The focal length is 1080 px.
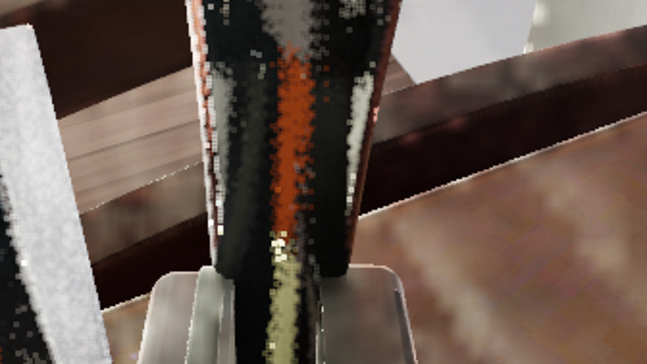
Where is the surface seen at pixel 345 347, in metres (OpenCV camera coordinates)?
(0.001, 0.011, 0.075)

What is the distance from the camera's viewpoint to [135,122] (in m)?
1.384

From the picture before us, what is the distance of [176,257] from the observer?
36.1 cm

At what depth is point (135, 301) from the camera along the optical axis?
0.940 feet

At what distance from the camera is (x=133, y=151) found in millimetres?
1350

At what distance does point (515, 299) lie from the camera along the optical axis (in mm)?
294

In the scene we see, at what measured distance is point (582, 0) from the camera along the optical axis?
2.845ft

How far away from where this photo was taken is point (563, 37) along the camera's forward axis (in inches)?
35.66

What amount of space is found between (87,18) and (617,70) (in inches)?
8.35

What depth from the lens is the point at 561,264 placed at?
0.993 ft

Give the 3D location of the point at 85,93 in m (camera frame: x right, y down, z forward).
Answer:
(-0.069, -0.026, 0.307)

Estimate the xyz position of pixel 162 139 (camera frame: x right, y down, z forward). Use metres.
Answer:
(-0.206, -0.054, 1.366)

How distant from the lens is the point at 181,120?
1.392 metres

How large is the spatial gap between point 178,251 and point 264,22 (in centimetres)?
29.6
